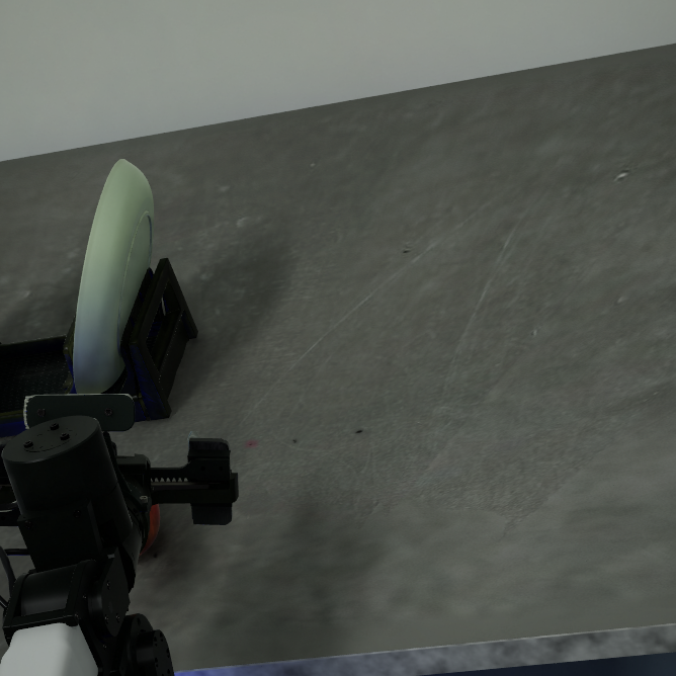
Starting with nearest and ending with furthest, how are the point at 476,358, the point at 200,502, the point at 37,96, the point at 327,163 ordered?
1. the point at 200,502
2. the point at 476,358
3. the point at 327,163
4. the point at 37,96

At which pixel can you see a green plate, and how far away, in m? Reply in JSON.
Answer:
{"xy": [125, 206], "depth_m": 1.737}

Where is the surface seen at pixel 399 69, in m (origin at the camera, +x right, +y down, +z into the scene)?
(0.058, -0.255, 2.128)

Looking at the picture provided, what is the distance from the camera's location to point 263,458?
172.0 cm

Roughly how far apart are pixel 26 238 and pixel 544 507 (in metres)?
0.723

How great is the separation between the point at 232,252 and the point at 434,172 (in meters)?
0.194

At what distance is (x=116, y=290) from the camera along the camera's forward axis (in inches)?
67.97

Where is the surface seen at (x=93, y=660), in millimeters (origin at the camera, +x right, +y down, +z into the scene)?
(-144, 190, 1319)

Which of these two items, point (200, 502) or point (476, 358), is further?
point (476, 358)

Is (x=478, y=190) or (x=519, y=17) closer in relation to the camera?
(x=478, y=190)

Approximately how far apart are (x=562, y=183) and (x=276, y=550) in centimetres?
47.3

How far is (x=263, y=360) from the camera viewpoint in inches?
72.05

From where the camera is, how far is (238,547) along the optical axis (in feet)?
5.381

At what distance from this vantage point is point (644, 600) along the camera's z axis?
58.00 inches

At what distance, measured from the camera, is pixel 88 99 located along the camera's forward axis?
220.4 centimetres

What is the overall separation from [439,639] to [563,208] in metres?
0.511

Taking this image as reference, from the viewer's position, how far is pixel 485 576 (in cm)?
153.7

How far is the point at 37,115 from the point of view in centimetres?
222.5
